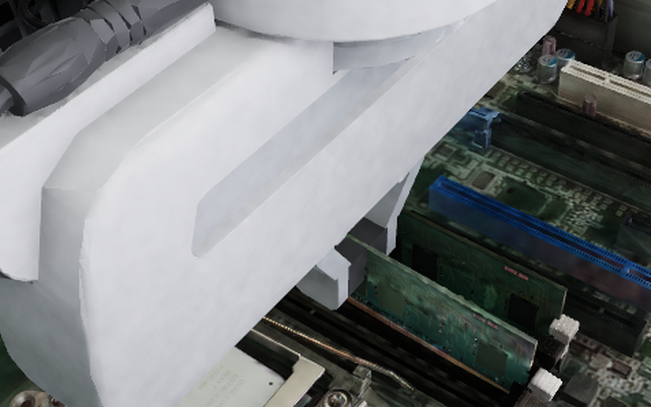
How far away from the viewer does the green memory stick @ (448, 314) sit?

The green memory stick @ (448, 314) is at a depth of 10.9 in.

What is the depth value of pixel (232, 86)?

Measured from the camera, pixel (232, 86) is 7.0 in away.

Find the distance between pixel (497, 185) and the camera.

Pixel (497, 185) lies at roughly 13.8 in from the camera.

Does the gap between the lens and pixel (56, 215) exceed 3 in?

Yes.

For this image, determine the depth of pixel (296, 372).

The depth of pixel (296, 372) is 11.3 in.

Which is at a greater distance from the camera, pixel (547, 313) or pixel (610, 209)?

Between pixel (547, 313) and pixel (610, 209), the greater distance from the camera belongs to pixel (610, 209).

